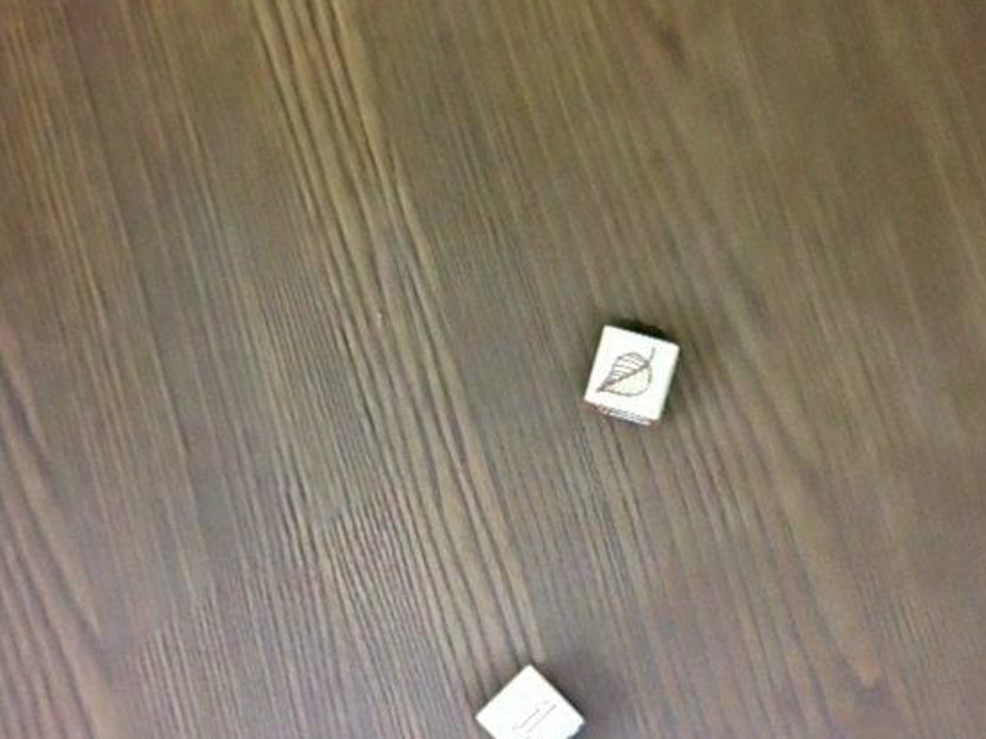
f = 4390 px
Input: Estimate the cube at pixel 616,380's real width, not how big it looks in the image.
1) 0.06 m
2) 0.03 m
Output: 2
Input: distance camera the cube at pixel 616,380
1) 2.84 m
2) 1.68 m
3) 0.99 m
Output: 2
